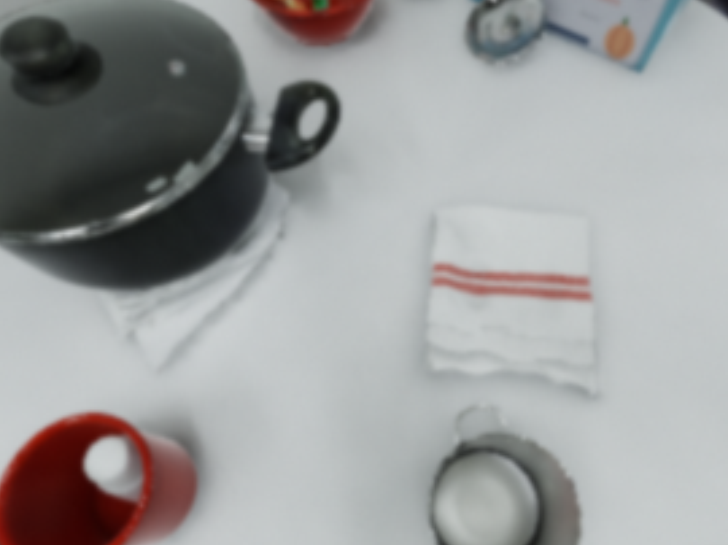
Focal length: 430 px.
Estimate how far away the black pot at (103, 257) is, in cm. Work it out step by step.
True span ~ 24.8 cm
Edge pixels: (56, 277), (339, 109)
Span in pixels = sqrt((339 - 56)**2 + (277 - 109)**2) = 329 px
Depth = focal length * true span / span in pixels = 430 * 24.8 / 329 = 32.4 cm
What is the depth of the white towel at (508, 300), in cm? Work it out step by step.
True span ~ 14.0 cm
Edge pixels: (429, 297), (592, 304)
Span in pixels = sqrt((592 - 429)**2 + (304 - 297)**2) = 163 px
Depth = focal length * true span / span in pixels = 430 * 14.0 / 163 = 36.9 cm
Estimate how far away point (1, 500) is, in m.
0.252
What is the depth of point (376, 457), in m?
0.340
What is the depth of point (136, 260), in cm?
31.6
